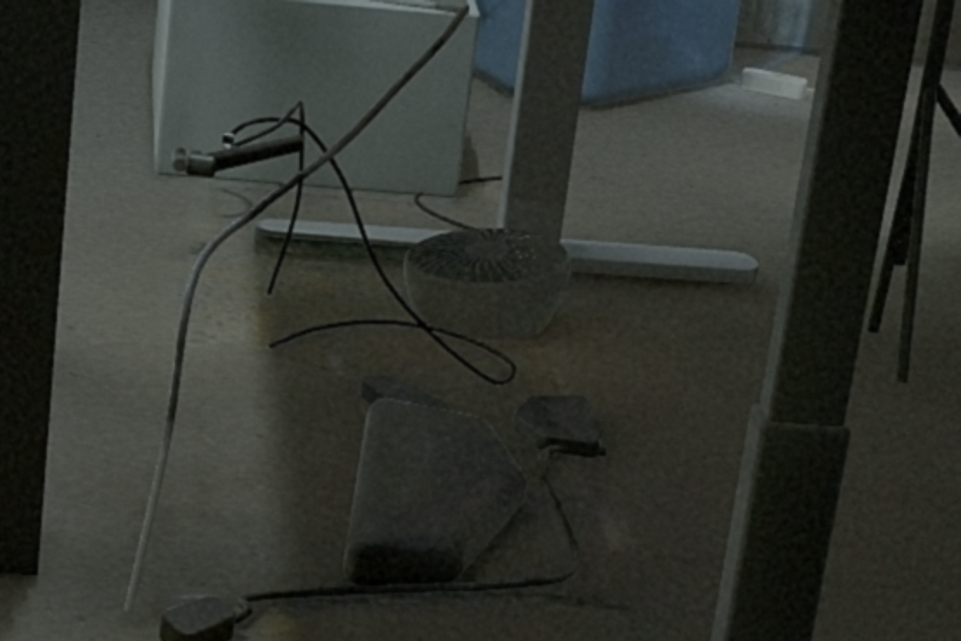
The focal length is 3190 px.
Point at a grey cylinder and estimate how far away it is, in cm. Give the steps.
Pixel: (459, 265)
Edges: (406, 284), (562, 284)
Size in pixels = 562 - 406 = 156 px
Actual size ~ 19.2 cm
Distance from the camera = focal length * actual size / size in pixels = 3190 * 19.2 / 156 = 392.6 cm
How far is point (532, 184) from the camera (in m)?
4.109
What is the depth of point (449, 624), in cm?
318.0
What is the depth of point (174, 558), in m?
3.245
